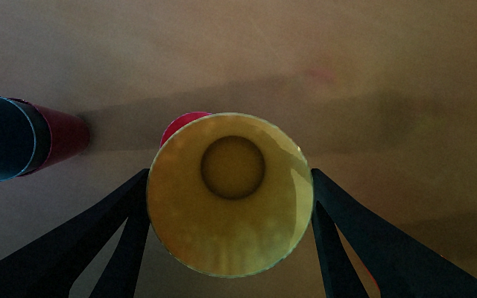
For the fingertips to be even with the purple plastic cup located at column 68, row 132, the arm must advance 13.1cm.
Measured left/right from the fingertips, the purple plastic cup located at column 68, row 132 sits 17.9cm left.
